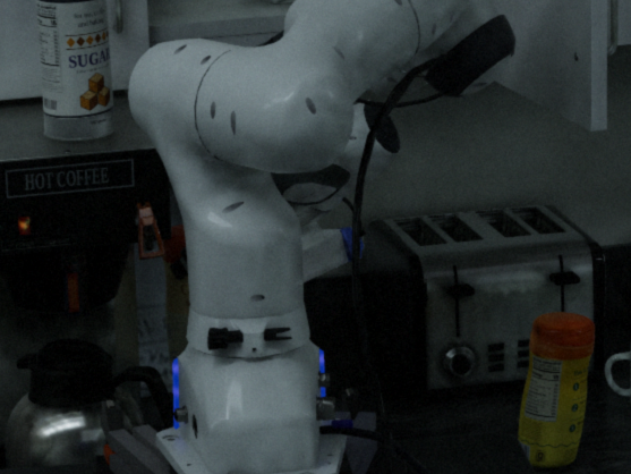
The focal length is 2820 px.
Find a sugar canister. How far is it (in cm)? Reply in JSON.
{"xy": [70, 68], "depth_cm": 309.4}
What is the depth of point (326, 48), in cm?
263.5
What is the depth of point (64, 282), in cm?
310.1
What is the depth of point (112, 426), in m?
2.900
